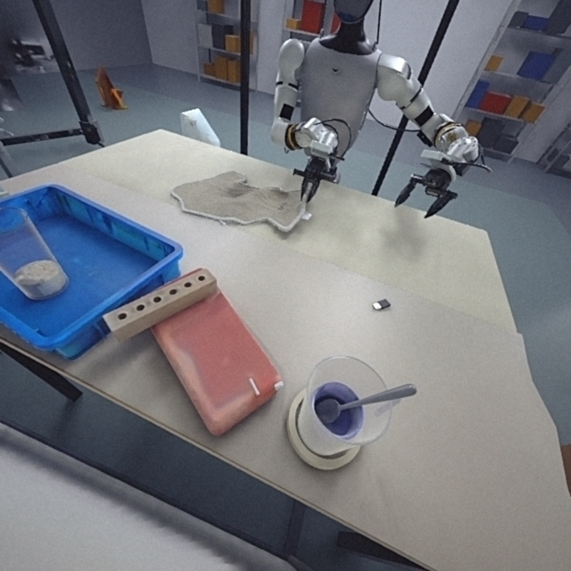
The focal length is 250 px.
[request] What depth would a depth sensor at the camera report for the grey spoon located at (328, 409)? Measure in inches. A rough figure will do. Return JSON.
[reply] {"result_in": 12}
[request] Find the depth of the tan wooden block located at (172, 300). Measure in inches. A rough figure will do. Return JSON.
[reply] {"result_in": 14}
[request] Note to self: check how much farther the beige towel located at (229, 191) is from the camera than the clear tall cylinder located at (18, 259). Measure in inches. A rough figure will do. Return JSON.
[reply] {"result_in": 13}
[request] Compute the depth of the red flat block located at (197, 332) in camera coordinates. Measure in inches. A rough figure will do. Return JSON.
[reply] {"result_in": 14}
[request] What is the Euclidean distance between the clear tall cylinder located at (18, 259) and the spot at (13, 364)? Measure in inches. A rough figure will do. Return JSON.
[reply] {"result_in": 43}
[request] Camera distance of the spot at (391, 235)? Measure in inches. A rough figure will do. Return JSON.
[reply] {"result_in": 27}
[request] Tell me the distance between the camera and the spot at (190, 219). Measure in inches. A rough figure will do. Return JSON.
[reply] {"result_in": 24}
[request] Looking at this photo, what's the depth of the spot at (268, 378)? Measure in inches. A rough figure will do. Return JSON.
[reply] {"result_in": 13}
